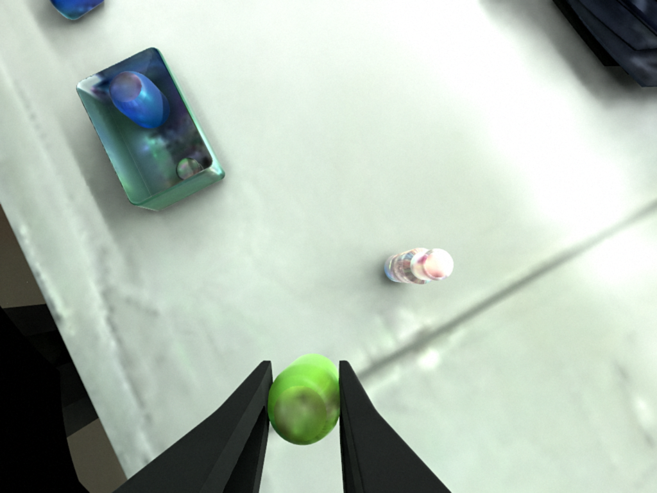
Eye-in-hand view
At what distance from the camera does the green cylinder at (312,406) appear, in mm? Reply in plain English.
Roughly 105 millimeters from the viewpoint.
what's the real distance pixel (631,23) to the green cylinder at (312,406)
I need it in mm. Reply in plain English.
I'd say 360 millimeters.
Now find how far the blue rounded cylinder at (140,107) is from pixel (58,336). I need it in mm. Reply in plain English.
Straight line: 321 millimeters.
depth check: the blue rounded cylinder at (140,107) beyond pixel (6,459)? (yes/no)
yes
